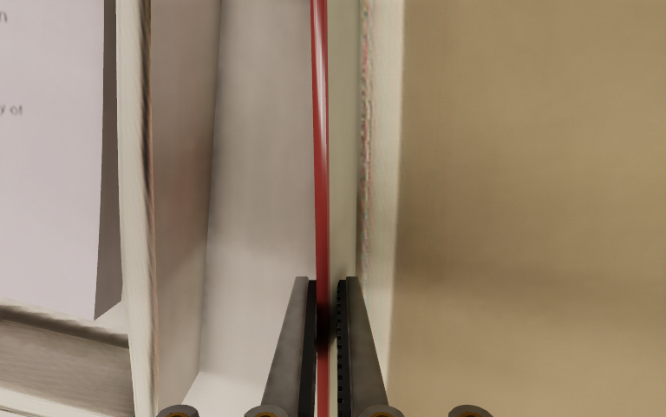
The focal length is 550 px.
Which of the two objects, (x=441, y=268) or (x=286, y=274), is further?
(x=286, y=274)

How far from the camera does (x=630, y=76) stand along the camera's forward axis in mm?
171

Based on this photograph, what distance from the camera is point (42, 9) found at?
174 millimetres

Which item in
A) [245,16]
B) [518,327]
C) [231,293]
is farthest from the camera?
[231,293]

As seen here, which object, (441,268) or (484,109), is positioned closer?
(484,109)

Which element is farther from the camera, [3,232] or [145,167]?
[3,232]

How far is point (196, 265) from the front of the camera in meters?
0.22

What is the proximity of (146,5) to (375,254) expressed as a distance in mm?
116

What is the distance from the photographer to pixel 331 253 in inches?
6.69

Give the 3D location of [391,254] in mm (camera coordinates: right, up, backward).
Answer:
(22, -17, -208)

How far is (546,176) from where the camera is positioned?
0.19 meters

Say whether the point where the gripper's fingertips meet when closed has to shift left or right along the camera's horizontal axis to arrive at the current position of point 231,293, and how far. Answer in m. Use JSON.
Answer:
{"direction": "left", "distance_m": 0.042}

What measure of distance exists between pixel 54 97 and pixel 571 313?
201 millimetres

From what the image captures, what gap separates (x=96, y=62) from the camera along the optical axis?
177 mm

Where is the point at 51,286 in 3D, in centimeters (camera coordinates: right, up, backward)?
(-10.8, -3.0, -20.9)

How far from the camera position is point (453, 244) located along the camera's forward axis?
20.2 cm

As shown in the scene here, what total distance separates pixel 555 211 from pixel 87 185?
0.17 metres

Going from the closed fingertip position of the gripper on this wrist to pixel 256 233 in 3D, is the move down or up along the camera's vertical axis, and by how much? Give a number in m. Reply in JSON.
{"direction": "up", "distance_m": 0.024}

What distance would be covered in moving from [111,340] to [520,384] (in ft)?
0.60

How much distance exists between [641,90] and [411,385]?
141mm

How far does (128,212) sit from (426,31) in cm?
11.2

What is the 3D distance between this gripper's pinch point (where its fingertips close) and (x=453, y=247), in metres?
0.05

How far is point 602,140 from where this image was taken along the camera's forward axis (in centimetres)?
17.9

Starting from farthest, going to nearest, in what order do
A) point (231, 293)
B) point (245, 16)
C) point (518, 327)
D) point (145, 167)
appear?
point (231, 293)
point (518, 327)
point (245, 16)
point (145, 167)

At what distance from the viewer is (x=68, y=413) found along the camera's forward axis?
0.22 meters

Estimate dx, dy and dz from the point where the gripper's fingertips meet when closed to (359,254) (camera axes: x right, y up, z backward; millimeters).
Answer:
(12, 17, -22)

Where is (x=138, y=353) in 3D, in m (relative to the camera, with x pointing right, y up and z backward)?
(-0.071, -0.052, -0.198)
